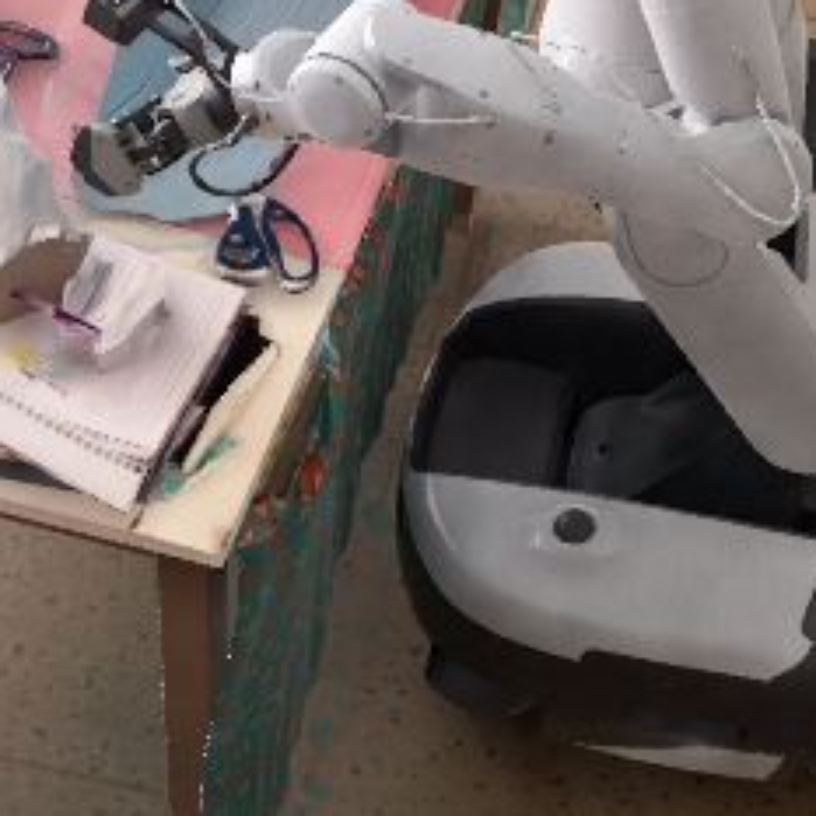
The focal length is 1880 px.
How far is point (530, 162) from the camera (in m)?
1.388
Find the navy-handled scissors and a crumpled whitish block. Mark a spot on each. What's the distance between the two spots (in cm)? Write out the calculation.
Navy-handled scissors: pixel (260, 236), depth ≈ 165.9 cm
Crumpled whitish block: pixel (117, 295), depth ≈ 152.9 cm
Difference across the image ≈ 10.8 cm
Depth difference = 165.9 - 152.9 = 13.0 cm
Total distance = √(difference across the image² + depth difference²) = √(10.8² + 13.0²) = 16.9 cm
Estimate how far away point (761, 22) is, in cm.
141.6
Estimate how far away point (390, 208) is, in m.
1.769
